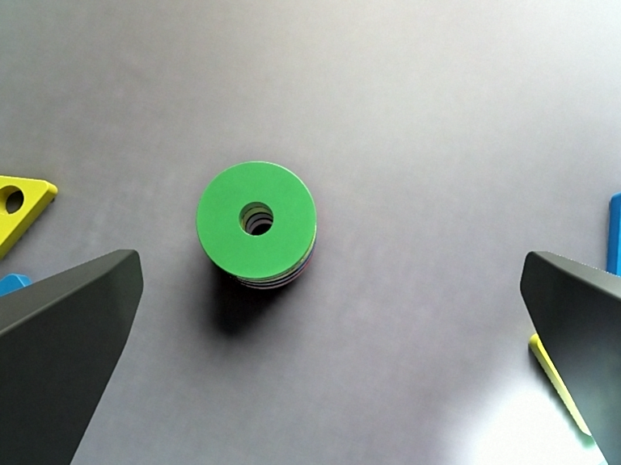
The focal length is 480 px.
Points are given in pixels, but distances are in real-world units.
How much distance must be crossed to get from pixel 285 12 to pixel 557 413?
0.21m

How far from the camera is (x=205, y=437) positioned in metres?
0.20

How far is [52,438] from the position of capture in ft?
0.25

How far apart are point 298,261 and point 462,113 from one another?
10.8cm

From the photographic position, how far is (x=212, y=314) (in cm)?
20.5

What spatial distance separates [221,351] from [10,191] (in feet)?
0.38

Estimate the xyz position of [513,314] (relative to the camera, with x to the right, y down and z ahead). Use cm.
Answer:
(8.7, 3.5, 20.5)

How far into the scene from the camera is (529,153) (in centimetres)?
21.7

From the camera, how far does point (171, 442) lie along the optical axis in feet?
0.64

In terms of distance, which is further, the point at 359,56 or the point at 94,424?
the point at 359,56

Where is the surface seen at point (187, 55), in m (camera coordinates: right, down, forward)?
(-0.058, -0.083, 0.225)

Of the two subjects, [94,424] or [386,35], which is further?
[386,35]

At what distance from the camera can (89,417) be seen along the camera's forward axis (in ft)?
0.29

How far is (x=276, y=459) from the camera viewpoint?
7.68 inches

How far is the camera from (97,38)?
22.7cm

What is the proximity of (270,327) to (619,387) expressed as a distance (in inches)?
5.62

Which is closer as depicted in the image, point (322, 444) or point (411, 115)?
point (322, 444)
